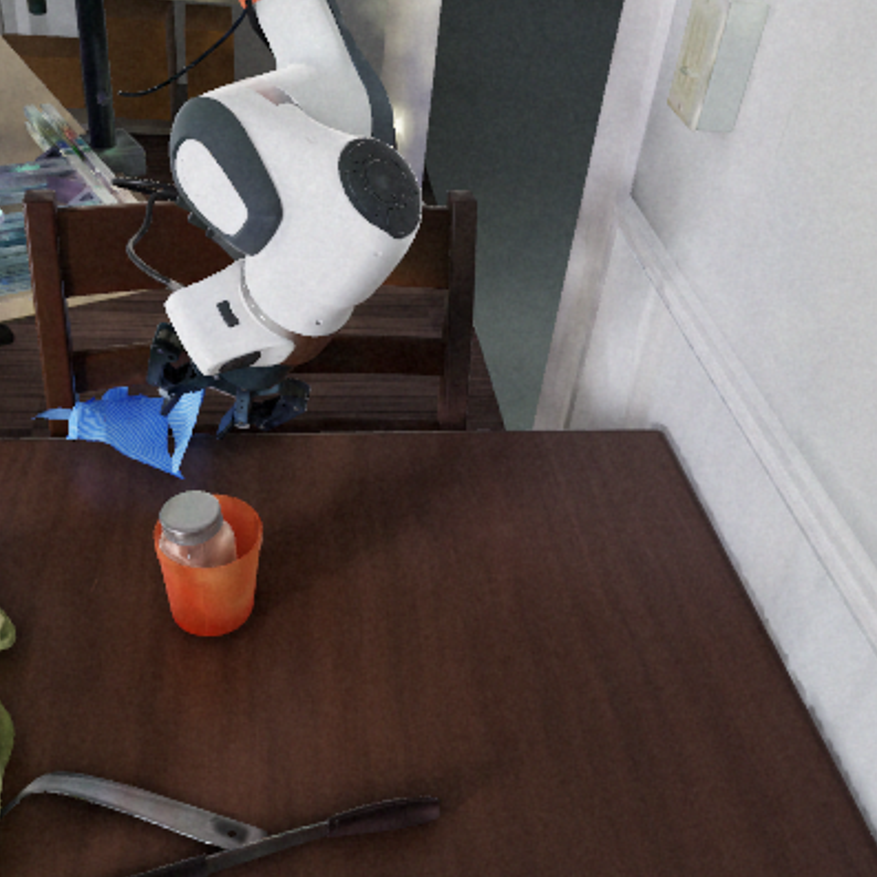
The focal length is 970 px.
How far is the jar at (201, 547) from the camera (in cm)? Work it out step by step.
Actual size ≈ 4.8 cm
Opposite edges: (165, 554), (233, 542)
Size in pixels = √((233 − 165)² + (554 − 542)²) = 69 px
Depth = focal length × actual size / size in pixels = 970 × 4.8 / 69 = 67.5 cm
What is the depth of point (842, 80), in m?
0.730
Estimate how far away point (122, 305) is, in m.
2.415
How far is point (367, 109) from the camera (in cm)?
71.7
